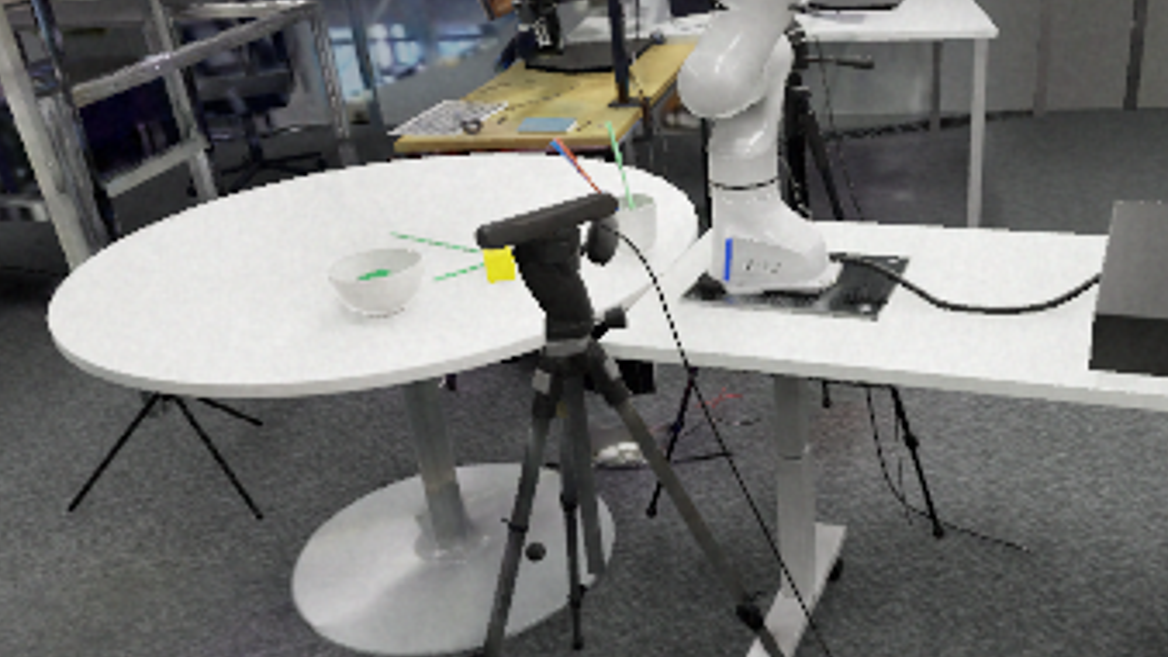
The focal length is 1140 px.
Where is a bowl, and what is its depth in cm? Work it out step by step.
Pixel: (399, 295)
Endpoints: (332, 283), (421, 283)
Apparent size = 421 - 332 = 89 px
Real size ~ 13.8 cm
Distance from the camera = focal length * real size / apparent size = 1140 * 13.8 / 89 = 176.8 cm
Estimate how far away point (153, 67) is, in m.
3.195
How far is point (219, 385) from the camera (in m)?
1.712
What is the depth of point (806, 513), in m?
2.115
